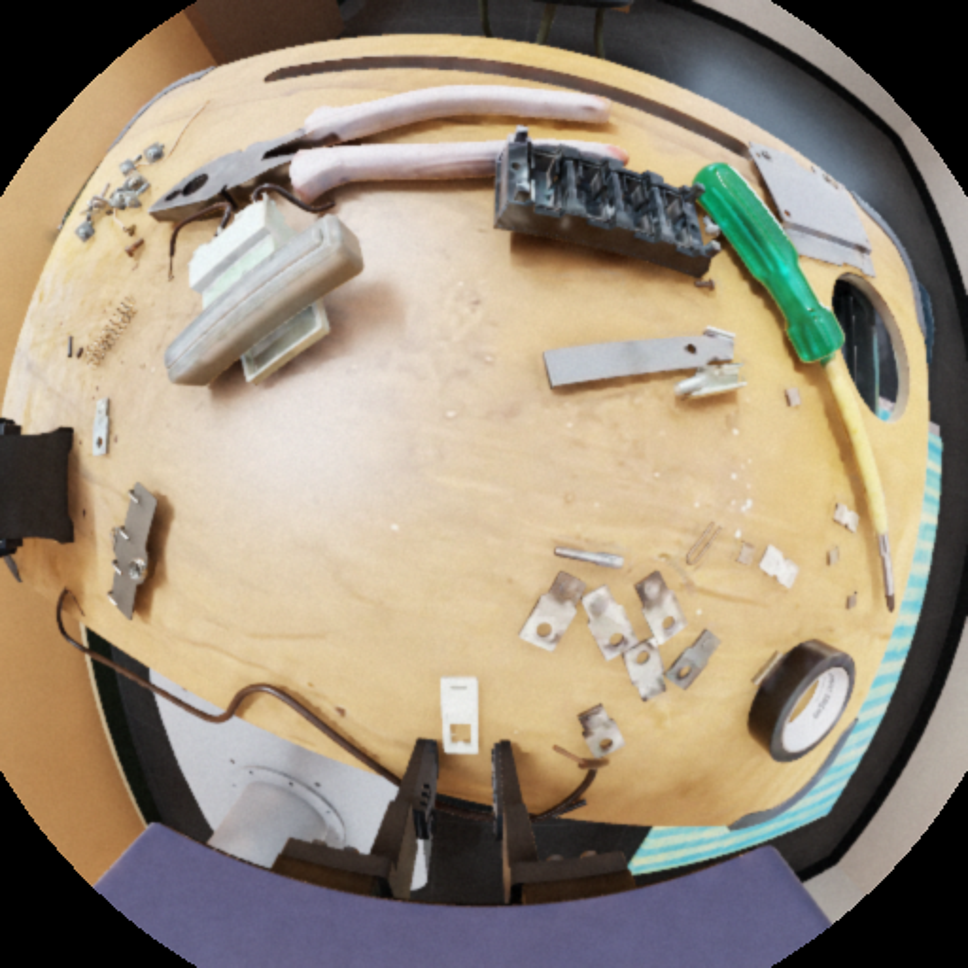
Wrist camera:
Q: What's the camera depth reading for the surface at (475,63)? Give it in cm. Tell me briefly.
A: Roughly 11.7 centimetres from the viewpoint.
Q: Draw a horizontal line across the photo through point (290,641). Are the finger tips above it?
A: No.
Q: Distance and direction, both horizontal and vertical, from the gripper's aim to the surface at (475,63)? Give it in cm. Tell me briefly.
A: 0.3 centimetres to the right and 32.3 centimetres up.
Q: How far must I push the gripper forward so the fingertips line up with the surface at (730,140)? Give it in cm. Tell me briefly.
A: Looks like 0.7 centimetres.
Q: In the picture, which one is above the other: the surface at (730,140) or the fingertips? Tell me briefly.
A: The surface at (730,140) appears above the fingertips in the picture.
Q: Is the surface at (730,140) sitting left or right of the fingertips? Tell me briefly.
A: Hmm, right.
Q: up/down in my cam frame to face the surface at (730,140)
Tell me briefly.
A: Should be up.
